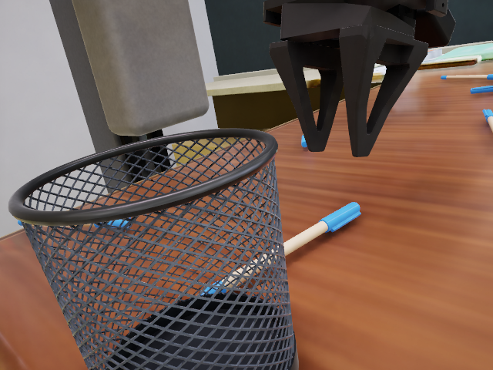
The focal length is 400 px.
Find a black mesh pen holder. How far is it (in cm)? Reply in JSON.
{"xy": [263, 325], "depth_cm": 19.2}
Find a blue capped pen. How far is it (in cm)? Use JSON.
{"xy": [349, 211], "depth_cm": 28.6}
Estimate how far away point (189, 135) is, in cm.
18.3
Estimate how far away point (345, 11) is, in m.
0.23
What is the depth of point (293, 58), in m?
0.26
